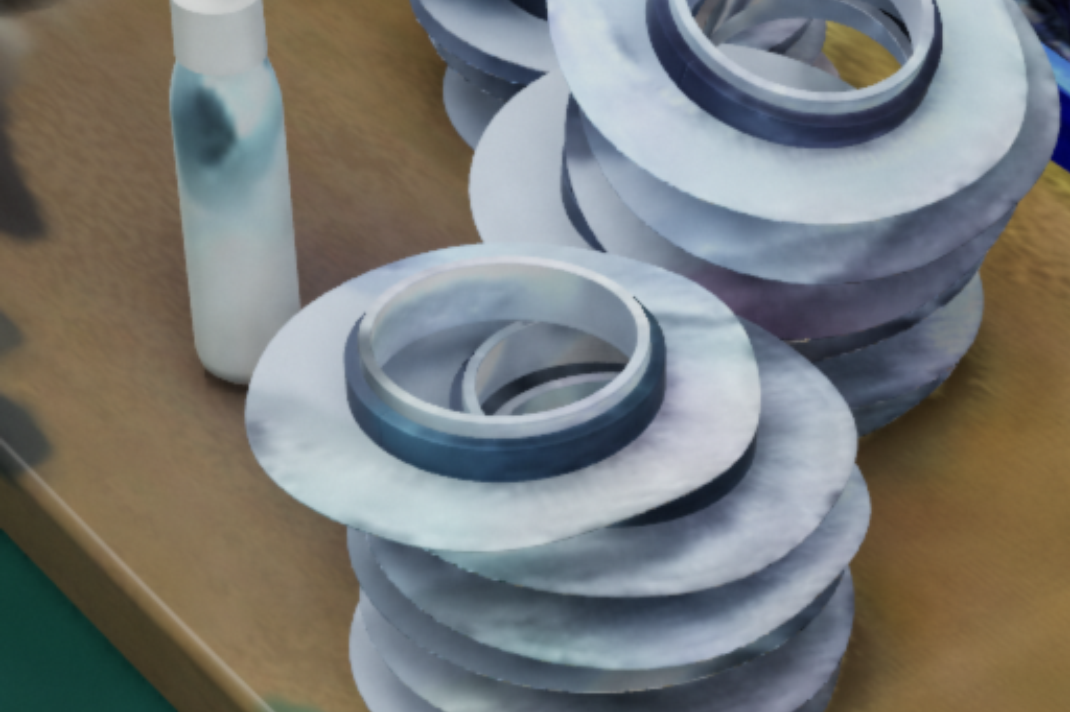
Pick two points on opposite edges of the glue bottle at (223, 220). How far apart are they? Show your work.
Physical span ≈ 2.6 cm
Opposite edges: (182, 224), (292, 214)
Apparent span = sqrt((292 - 182)^2 + (224 - 214)^2) = 110 px
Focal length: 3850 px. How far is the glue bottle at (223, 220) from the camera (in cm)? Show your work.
Depth = focal length * physical span / apparent span = 3850 * 2.6 / 110 = 91.0 cm
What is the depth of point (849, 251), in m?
0.866
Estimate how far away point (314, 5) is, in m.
1.096
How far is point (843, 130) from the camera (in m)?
0.852
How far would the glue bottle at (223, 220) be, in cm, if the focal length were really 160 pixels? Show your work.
Depth = focal length * physical span / apparent span = 160 * 2.6 / 110 = 3.8 cm
